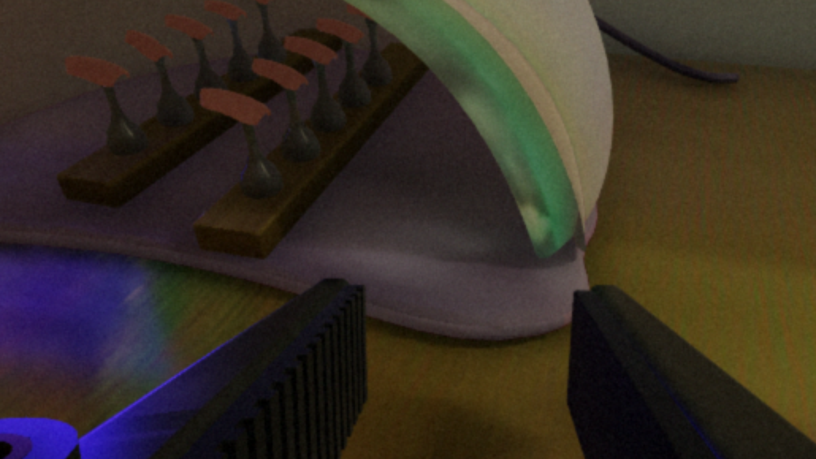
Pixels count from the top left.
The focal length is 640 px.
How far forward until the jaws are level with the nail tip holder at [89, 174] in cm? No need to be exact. 7
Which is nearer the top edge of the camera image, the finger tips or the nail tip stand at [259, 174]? the nail tip stand at [259, 174]
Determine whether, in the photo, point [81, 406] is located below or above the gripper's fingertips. below
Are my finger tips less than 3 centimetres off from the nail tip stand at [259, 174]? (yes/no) no
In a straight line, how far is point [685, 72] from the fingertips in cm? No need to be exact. 20
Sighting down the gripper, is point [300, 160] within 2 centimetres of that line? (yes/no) no
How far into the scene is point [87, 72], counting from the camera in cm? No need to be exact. 17
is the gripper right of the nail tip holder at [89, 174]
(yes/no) yes
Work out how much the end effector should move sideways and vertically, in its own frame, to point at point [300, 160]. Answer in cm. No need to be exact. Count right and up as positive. -5, 3
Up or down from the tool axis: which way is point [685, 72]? up
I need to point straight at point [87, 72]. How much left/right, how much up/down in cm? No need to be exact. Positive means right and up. -10, 5
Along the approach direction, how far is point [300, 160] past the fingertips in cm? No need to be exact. 7
